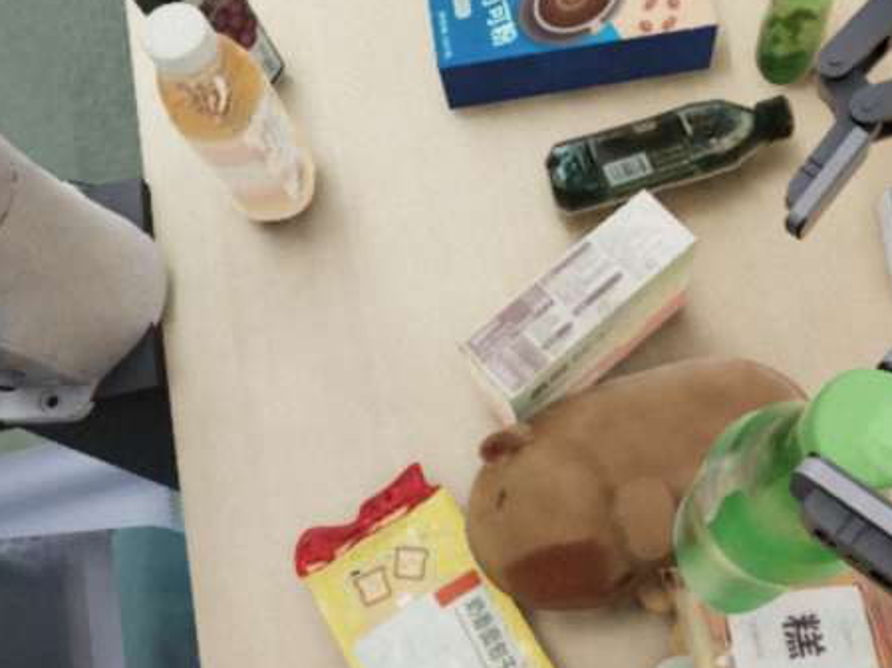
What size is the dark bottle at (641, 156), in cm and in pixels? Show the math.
True size ≈ 16.2 cm
Opposite edges: (546, 184), (766, 120)
Size in the image = √((766 - 546)² + (184 - 120)²) = 229 px
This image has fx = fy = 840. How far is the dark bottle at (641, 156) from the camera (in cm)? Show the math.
Depth = focal length · true size / size in the image = 840 · 16.2 / 229 = 59.4 cm
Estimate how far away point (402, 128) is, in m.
0.65
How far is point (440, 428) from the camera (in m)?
0.57
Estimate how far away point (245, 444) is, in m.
0.58
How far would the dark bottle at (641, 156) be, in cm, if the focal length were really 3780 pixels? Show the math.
Depth = focal length · true size / size in the image = 3780 · 16.2 / 229 = 267.4 cm
